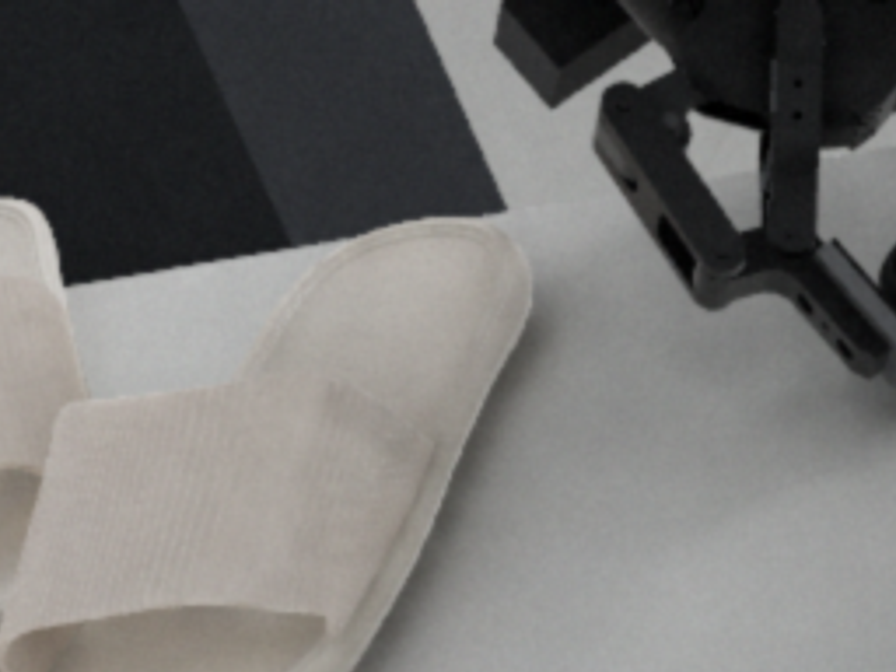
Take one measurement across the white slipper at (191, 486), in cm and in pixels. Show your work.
Real size ≈ 10.5 cm
Edges: (56, 424), (403, 584)
Size in the image = √((403 - 56)² + (584 - 424)²) = 382 px
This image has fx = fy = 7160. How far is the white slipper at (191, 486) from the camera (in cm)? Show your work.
Depth = focal length × real size / size in the image = 7160 × 10.5 / 382 = 196.8 cm
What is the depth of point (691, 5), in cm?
184.1
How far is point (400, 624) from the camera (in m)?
1.837
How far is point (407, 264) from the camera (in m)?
1.969
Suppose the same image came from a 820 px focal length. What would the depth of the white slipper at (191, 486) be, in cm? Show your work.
Depth = focal length × real size / size in the image = 820 × 10.5 / 382 = 22.5 cm
